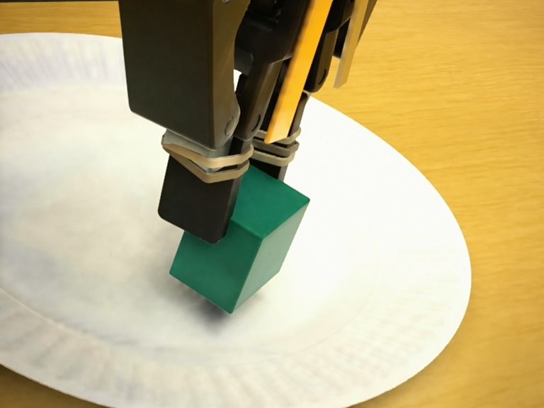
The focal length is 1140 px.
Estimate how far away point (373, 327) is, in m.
0.371
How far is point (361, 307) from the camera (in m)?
0.384
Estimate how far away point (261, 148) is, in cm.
36.3
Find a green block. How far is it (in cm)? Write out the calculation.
Location: (244, 268)
Opposite edges: (202, 296), (279, 179)
Size in the image = sqrt((279 - 202)^2 + (296 - 179)^2) = 140 px
Real size ≈ 4.5 cm
Depth = focal length * real size / size in the image = 1140 * 4.5 / 140 = 36.6 cm
